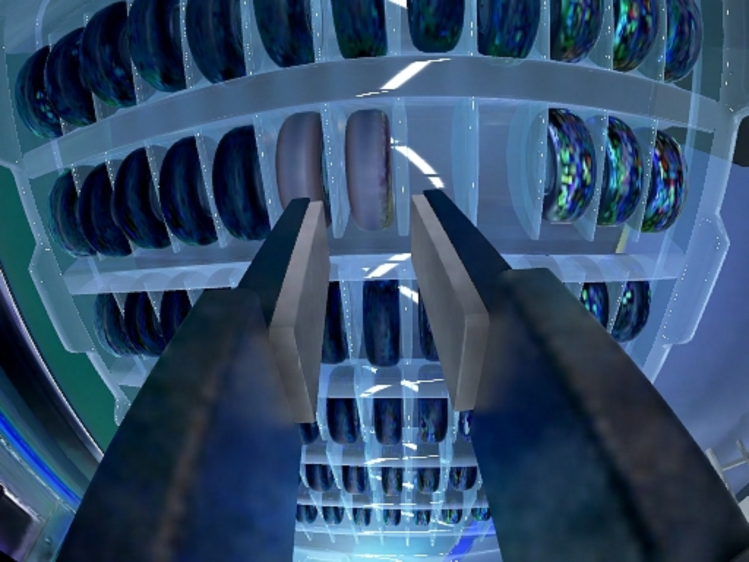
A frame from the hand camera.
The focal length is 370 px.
> Checking alignment with the tray wheel located at column 95, row 57: does the arm go left or right? Reply in plain English.
Left, that's it.
> Which way is pixel column 280, row 16, left or right of the gripper jaws? Reply in plain English.
That's left.
> need the TCP aimed at the tray wheel located at column 95, row 57, camera frame up or down? Reply in plain English.
Up, in its own frame.
